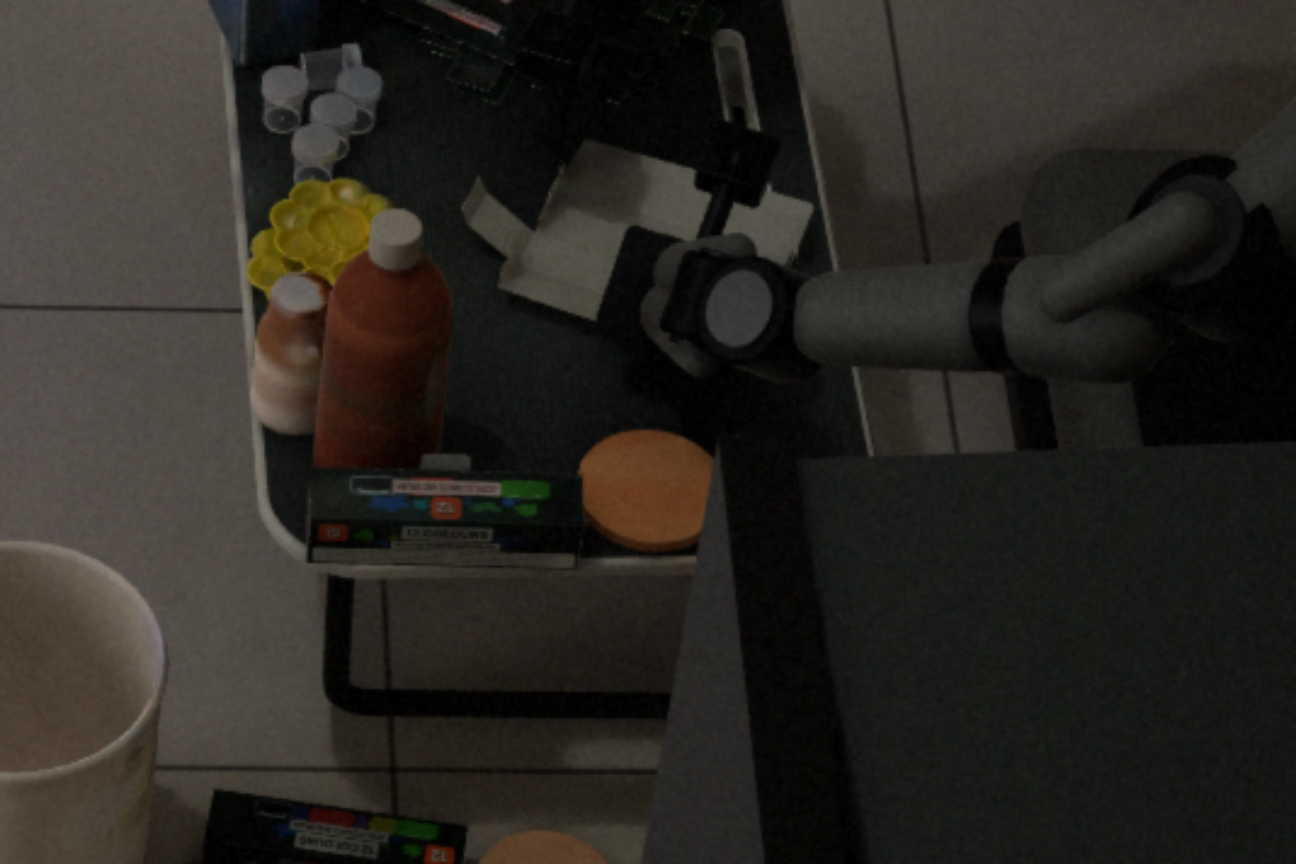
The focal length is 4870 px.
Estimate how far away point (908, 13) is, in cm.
361.5
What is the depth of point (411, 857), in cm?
301.8
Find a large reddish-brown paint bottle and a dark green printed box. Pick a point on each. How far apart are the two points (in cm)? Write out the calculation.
Large reddish-brown paint bottle: pixel (372, 387), depth ~ 283.4 cm
Dark green printed box: pixel (496, 503), depth ~ 286.7 cm
Offset in the image plane ~ 10.0 cm
Depth offset = 286.7 - 283.4 = 3.3 cm
Straight-line distance = sqrt(offset in the image plane**2 + depth offset**2) = sqrt(10.0**2 + 3.3**2) = 10.5 cm
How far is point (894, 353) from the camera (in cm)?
270.8
